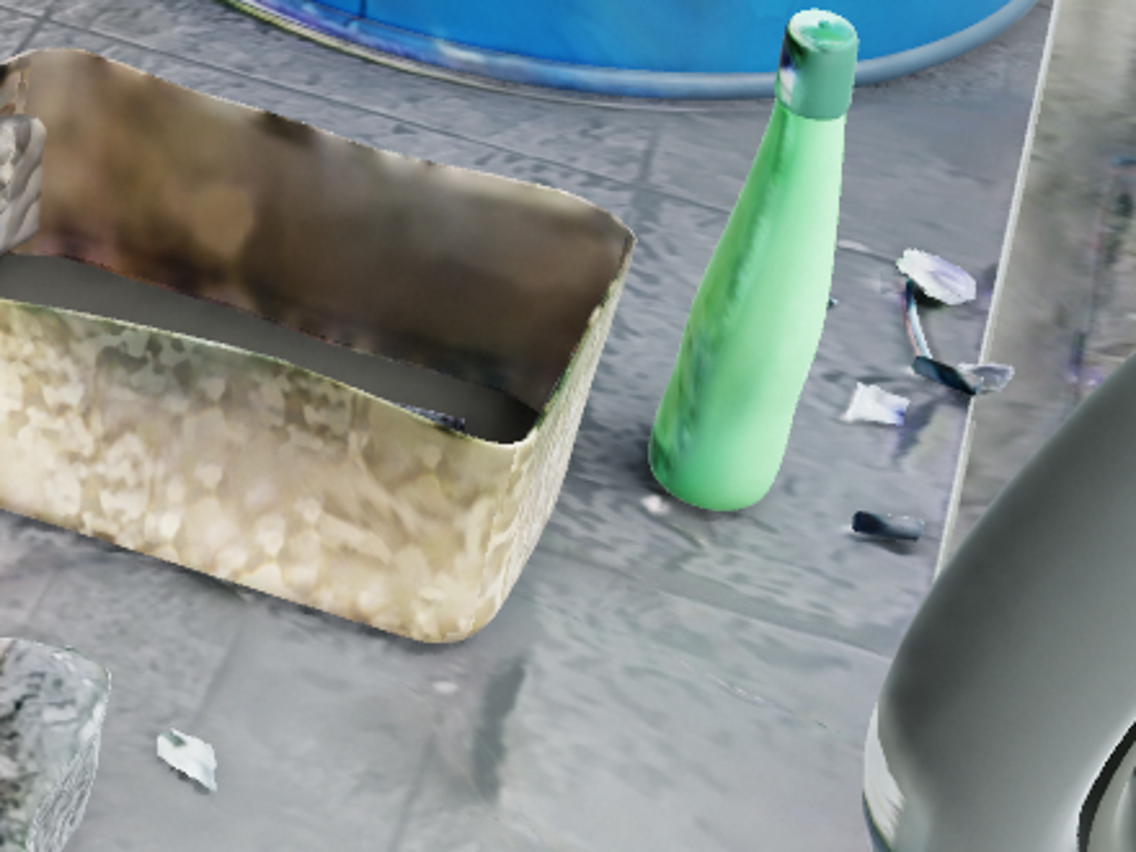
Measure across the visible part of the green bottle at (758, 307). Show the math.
Physical size ≈ 5.3 cm
Opposite edges: (697, 289), (821, 327)
Apparent size = √((821 − 697)² + (327 − 289)²) = 130 px
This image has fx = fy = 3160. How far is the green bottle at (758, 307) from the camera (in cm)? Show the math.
Depth = focal length × physical size / apparent size = 3160 × 5.3 / 130 = 128.8 cm
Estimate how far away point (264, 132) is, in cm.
131.2
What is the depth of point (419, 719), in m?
1.203
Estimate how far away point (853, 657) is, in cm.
128.4
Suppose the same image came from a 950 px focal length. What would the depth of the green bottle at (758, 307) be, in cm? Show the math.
Depth = focal length × physical size / apparent size = 950 × 5.3 / 130 = 38.7 cm
